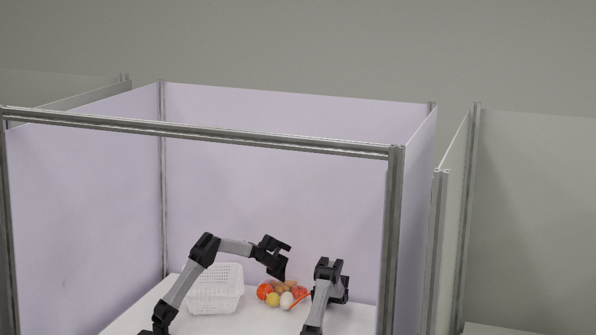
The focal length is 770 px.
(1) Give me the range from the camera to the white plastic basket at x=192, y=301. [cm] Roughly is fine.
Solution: 325 centimetres
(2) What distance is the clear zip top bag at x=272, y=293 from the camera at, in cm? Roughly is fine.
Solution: 337 centimetres
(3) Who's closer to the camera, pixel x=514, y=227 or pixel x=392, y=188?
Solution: Pixel x=392, y=188
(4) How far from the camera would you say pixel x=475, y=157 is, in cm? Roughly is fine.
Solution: 309 centimetres
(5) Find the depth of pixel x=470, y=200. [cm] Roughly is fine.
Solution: 314 centimetres
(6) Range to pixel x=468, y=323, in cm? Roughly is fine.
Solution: 329 centimetres
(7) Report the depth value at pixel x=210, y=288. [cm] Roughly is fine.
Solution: 354 centimetres
